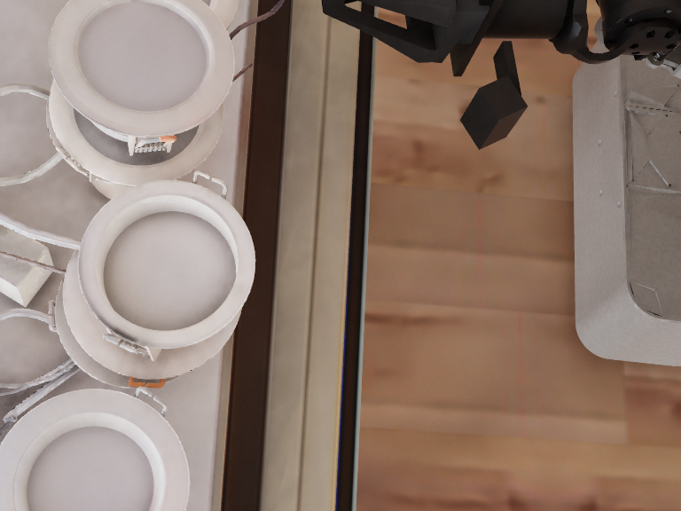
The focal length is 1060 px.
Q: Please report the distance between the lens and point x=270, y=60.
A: The z-distance from the camera to point x=270, y=60 is 74.3 centimetres.
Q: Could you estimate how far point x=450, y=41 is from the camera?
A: The estimated depth of point x=450, y=41 from the camera is 70.3 centimetres.
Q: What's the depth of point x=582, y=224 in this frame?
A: Along the camera's viewing axis, point x=582, y=224 is 157.9 centimetres out.
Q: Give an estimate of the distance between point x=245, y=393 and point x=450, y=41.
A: Point x=245, y=393 and point x=450, y=41 sit about 26.6 centimetres from each other.
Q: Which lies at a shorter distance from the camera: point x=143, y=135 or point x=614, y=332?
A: Comparing how far point x=143, y=135 and point x=614, y=332 are from the camera, the nearer is point x=143, y=135.
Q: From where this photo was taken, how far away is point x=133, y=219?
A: Judging by eye, point x=133, y=219 is 55.2 centimetres from the camera.
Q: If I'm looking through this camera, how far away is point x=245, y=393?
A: From where the picture was taken, point x=245, y=393 is about 65.6 centimetres away.
